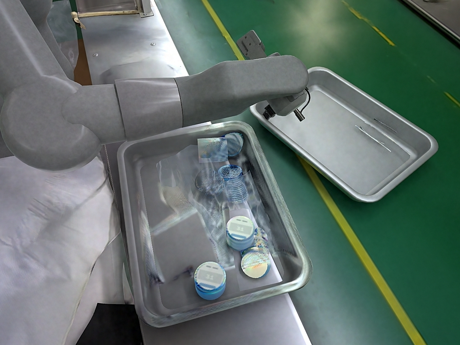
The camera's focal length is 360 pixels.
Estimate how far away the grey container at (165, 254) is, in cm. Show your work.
Real size ≈ 27.5 cm
Edges: (126, 239), (282, 195)
Size in the image = sqrt((282 - 126)^2 + (239 - 195)^2) = 162 px
Distance = focal length * real size / size in the image = 360 * 27.5 / 162 = 61.1 cm
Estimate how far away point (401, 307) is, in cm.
59.8
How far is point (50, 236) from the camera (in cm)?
57.8
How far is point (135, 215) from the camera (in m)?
0.628
